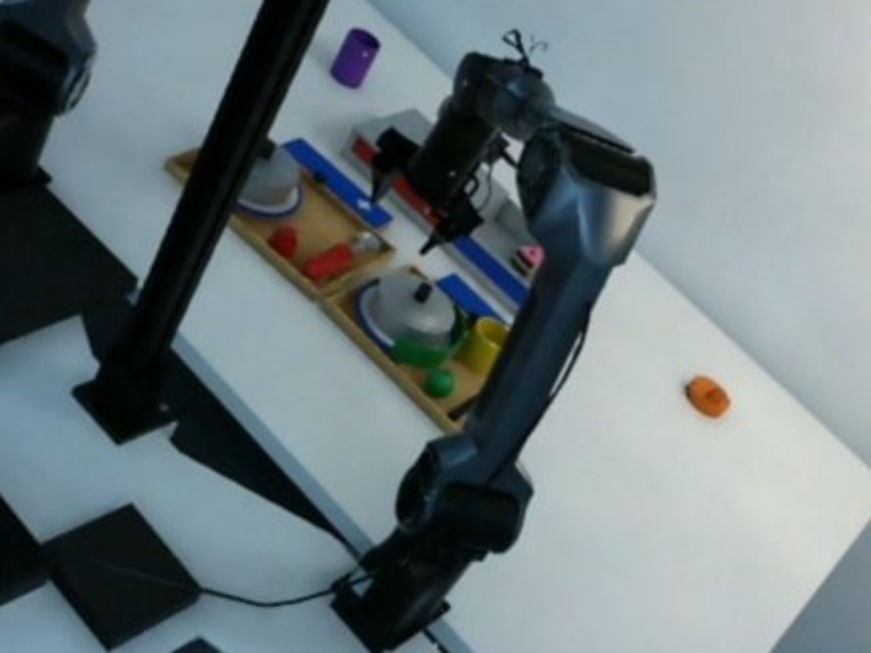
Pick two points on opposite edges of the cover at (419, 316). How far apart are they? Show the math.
Actual size: about 9.3 cm
Endpoints: (376, 288), (446, 334)
Size in pixels = sqrt((446 - 376)^2 + (334 - 288)^2) = 84 px
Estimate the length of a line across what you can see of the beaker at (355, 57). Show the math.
Actual size: about 8.1 cm
Endpoints: (342, 84), (368, 32)
Size in pixels = sqrt((368 - 342)^2 + (84 - 32)^2) = 58 px
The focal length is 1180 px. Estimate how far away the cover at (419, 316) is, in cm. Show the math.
Distance from the camera = focal length * actual size / size in pixels = 1180 * 9.3 / 84 = 130.6 cm
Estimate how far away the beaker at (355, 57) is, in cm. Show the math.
Distance from the camera = focal length * actual size / size in pixels = 1180 * 8.1 / 58 = 164.8 cm
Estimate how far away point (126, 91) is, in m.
1.40
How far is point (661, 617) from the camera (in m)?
1.22
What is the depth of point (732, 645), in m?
1.25
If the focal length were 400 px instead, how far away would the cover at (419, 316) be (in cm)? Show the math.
Distance from the camera = focal length * actual size / size in pixels = 400 * 9.3 / 84 = 44.3 cm
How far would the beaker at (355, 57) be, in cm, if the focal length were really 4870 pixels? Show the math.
Distance from the camera = focal length * actual size / size in pixels = 4870 * 8.1 / 58 = 680.1 cm
